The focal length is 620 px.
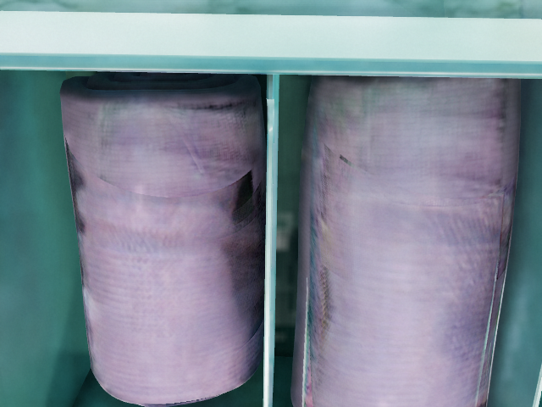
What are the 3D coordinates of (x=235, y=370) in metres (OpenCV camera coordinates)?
(-0.009, 0.043, 0.163)

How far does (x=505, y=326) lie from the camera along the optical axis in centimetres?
14.8

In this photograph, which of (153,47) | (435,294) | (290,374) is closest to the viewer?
(153,47)

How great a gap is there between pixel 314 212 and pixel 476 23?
5.9 cm

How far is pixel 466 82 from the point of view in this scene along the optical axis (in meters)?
0.120

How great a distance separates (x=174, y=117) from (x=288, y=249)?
0.238 feet

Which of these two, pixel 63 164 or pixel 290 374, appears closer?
pixel 63 164

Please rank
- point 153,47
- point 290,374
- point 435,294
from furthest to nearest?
1. point 290,374
2. point 435,294
3. point 153,47

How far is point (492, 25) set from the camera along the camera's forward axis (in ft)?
0.468

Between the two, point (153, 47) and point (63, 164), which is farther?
point (63, 164)

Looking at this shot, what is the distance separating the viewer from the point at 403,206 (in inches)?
5.00

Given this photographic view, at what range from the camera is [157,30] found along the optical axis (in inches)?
4.69

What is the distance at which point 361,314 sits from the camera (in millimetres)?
136

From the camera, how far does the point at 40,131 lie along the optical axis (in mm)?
156

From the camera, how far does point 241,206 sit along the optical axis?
0.147 meters

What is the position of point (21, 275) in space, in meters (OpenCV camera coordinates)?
(-0.059, 0.017, 0.148)

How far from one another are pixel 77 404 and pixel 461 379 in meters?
0.112

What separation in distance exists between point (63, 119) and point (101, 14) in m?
0.030

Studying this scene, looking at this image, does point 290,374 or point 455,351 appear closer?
point 455,351

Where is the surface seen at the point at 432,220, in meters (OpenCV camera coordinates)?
(0.033, 0.004, 0.127)

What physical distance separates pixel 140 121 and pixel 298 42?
45 millimetres

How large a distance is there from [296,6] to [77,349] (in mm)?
119

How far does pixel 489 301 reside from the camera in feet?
0.452
